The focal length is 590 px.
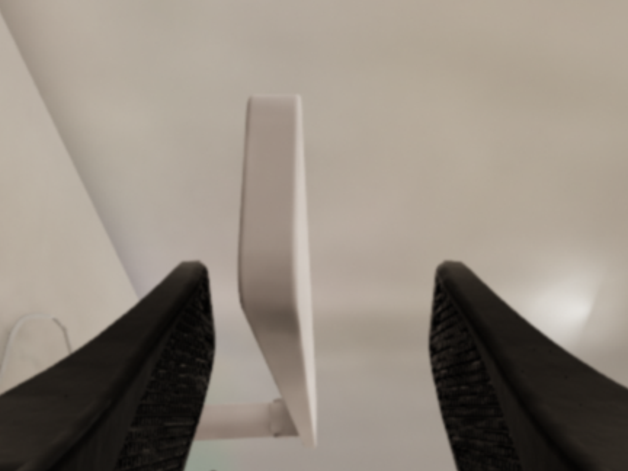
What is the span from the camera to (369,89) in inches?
28.17

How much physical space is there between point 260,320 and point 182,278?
0.024 meters

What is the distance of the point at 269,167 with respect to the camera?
3.38 inches

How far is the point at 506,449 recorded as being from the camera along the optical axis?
0.251 ft

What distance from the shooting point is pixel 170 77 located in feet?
2.311

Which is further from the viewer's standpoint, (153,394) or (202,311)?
(202,311)

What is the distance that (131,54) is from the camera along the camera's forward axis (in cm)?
68.3

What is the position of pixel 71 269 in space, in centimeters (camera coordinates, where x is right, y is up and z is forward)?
(-30.9, -4.4, 75.5)

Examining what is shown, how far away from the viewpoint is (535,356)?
8.1 centimetres

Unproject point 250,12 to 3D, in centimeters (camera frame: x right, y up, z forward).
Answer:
(-6.9, 24.4, 64.8)

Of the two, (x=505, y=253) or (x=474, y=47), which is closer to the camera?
(x=474, y=47)

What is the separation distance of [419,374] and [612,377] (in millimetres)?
374

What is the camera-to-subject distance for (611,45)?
2.218 feet

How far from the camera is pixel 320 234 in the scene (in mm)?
889

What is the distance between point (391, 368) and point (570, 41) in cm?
68.2

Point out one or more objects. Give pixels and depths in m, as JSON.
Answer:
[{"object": "white power cord", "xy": [18, 323], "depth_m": 0.591}, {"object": "white desk lamp", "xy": [276, 227], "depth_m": 0.082}]

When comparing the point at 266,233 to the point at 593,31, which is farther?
the point at 593,31

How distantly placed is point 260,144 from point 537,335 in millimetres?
49
